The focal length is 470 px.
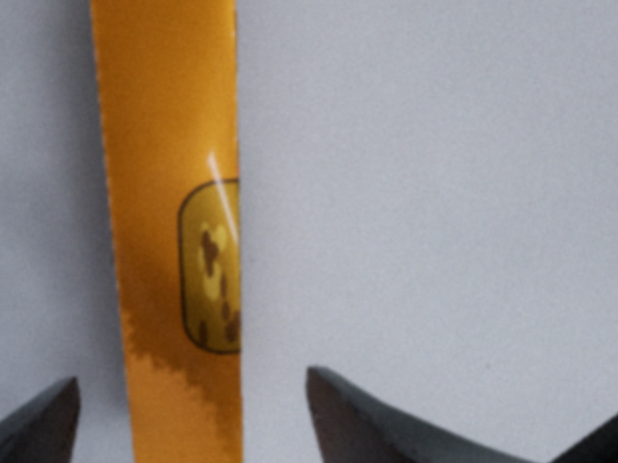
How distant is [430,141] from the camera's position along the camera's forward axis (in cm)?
20.3

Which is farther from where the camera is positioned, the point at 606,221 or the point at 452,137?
the point at 606,221

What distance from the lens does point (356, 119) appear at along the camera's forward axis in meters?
0.193

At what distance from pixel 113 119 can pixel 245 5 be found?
2.86 inches

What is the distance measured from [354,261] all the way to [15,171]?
139mm

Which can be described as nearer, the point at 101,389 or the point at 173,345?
the point at 173,345

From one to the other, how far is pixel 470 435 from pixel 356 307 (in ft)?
0.293

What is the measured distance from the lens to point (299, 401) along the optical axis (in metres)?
0.212

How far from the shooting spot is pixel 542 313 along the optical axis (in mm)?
234

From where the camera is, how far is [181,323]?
0.475 ft

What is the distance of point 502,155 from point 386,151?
0.151ft

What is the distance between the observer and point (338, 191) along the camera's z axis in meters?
0.197

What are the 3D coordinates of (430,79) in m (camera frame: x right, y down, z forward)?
(0.041, -0.055, 0.197)

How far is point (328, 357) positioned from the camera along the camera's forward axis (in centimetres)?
21.1

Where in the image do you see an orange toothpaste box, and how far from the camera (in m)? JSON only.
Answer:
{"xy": [183, 179], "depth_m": 0.136}

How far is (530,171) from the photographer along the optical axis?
0.711ft

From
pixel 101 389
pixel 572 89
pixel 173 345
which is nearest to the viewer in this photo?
pixel 173 345

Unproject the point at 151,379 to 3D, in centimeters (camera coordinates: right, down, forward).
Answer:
(-5.2, 4.9, 14.6)
